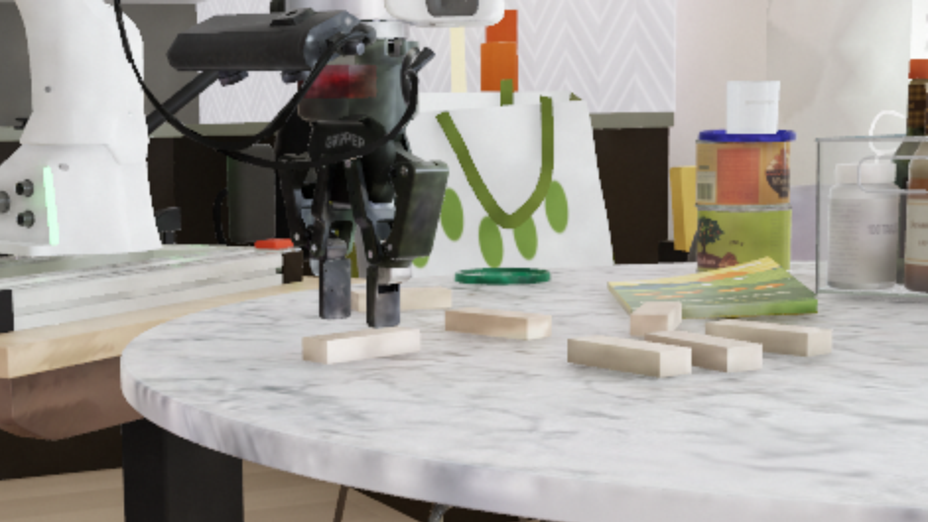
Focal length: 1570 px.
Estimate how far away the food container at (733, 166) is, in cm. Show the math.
True size ≈ 8.2 cm
Edges: (695, 174), (789, 174)
Size in the image = 789 − 695 = 94 px
Depth = focal length × true size / size in the image = 1570 × 8.2 / 94 = 137.0 cm
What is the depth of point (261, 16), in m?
0.899
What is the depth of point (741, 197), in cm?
140.2
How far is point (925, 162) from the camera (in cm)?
119.3
